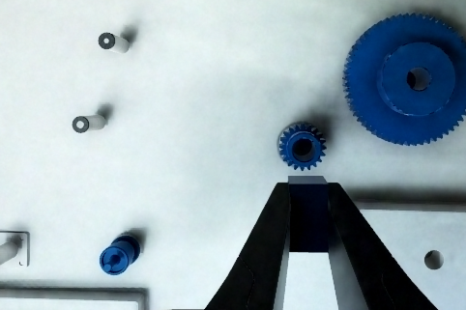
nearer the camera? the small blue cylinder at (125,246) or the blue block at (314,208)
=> The blue block is in front.
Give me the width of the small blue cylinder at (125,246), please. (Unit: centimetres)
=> Around 1.3 centimetres, I'd say.
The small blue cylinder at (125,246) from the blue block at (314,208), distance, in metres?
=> About 0.115 metres, straight-line.
